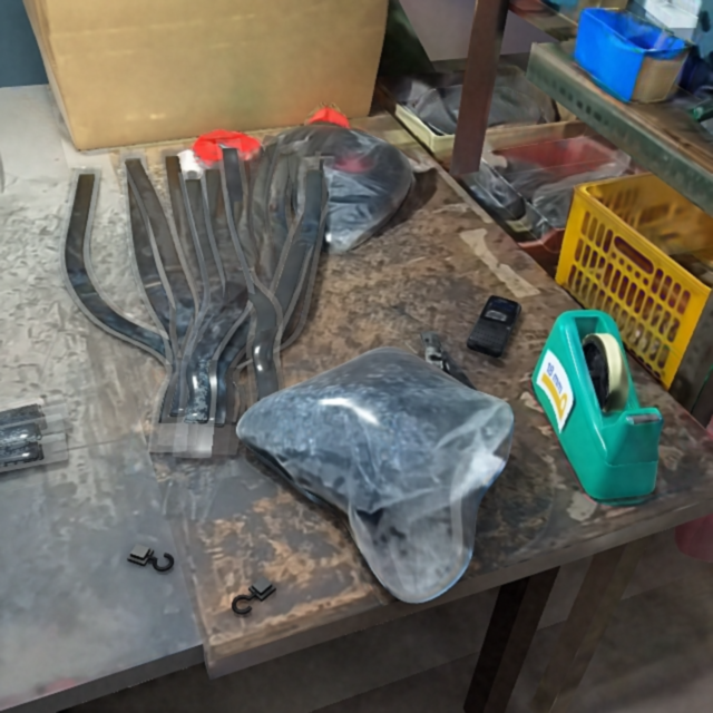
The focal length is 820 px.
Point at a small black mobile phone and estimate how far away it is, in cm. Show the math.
Position in the image: (502, 319)
Opposite edges: (477, 318), (511, 333)
Size in the image = sqrt((511 - 477)^2 + (333 - 318)^2) = 37 px
Physical size: about 4.8 cm
Distance from the camera = focal length * physical size / size in the image = 820 * 4.8 / 37 = 106.4 cm
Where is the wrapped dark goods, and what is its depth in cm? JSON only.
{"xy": [368, 181], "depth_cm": 126.4}
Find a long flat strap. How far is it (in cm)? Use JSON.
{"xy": [308, 223], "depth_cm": 118.8}
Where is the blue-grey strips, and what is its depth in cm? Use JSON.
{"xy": [226, 302], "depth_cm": 105.3}
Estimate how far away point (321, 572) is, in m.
0.776
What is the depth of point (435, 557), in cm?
74.0
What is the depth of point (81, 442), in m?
0.887
